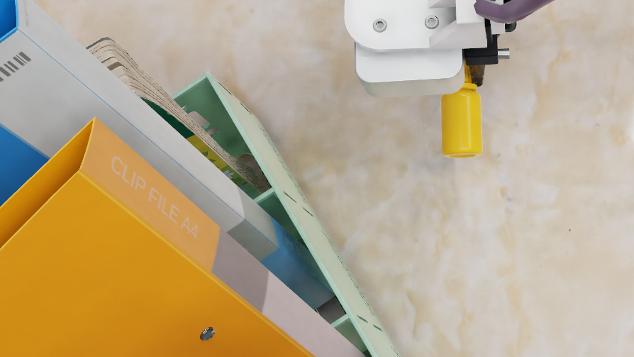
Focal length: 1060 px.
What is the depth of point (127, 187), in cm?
36.7
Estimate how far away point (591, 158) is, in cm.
61.9
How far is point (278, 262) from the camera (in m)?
0.562
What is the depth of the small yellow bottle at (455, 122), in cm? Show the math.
Physical size ≈ 2.1 cm
Endpoints: (441, 123), (481, 122)
Size in the image = sqrt((481 - 441)^2 + (123 - 122)^2) = 40 px
Depth = focal length * physical size / size in the image = 1060 * 2.1 / 40 = 55.6 cm
